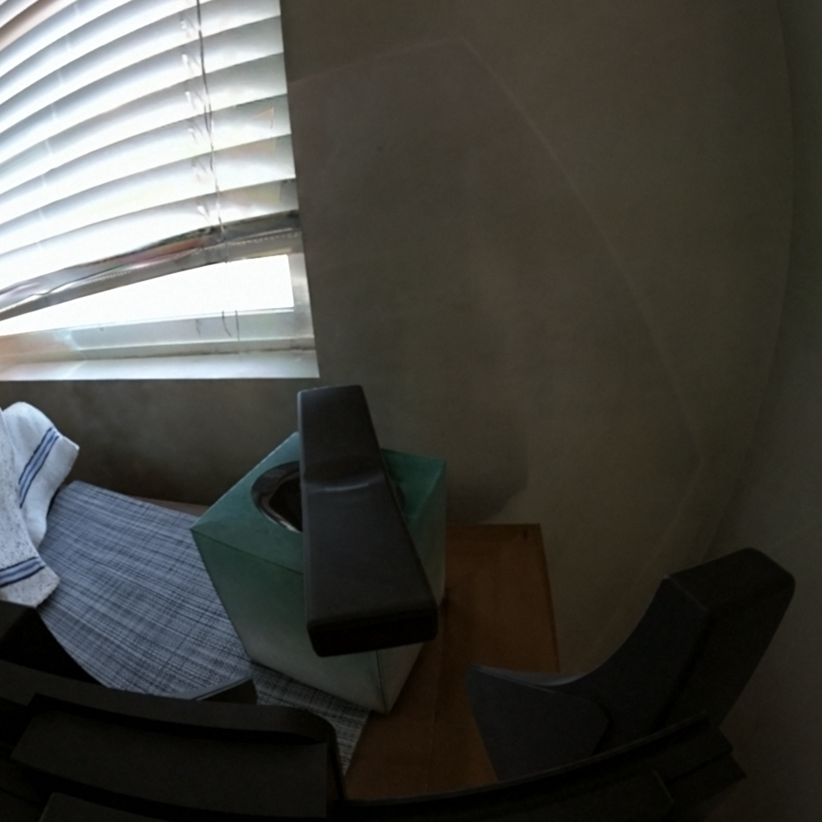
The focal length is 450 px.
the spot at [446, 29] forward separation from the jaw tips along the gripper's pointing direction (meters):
0.239
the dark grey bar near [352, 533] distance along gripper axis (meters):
0.058
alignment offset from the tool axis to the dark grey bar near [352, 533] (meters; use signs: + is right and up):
(-0.001, 0.028)
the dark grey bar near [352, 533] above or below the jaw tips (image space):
above
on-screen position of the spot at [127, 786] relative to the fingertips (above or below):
below
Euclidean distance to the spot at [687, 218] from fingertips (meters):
0.423
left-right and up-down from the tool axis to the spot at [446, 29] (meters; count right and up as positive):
(0.081, 0.352)
